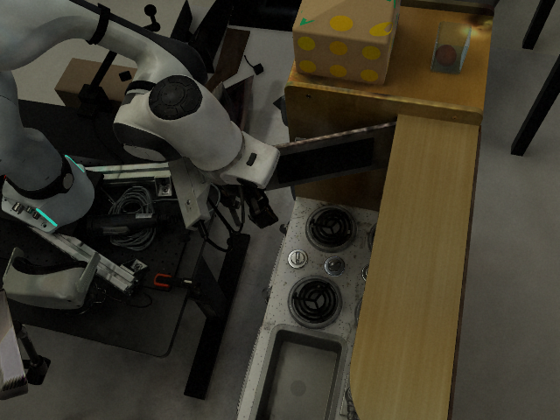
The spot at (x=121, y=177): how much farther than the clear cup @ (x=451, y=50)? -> 0.31 m
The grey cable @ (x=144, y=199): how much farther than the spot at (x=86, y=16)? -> 0.57 m
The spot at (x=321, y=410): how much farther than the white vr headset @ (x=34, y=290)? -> 0.19 m
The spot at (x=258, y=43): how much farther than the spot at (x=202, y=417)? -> 0.74 m
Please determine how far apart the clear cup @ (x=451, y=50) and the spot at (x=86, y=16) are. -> 0.65 m
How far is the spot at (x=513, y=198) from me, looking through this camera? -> 2.03 m
